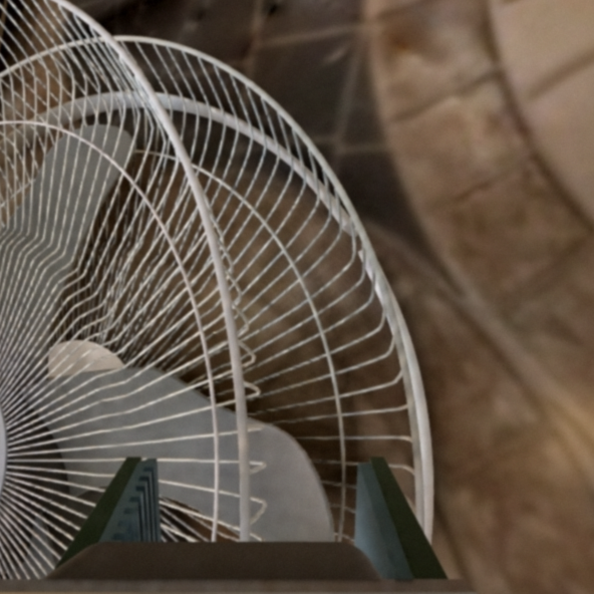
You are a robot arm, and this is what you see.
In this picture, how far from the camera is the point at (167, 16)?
33.0 centimeters
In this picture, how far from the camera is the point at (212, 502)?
20.5 centimeters
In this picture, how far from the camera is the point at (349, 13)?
26.7 centimeters
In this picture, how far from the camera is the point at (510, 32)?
22.8 centimeters
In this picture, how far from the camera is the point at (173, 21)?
32.6 centimeters
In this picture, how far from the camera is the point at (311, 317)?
23.1 centimeters
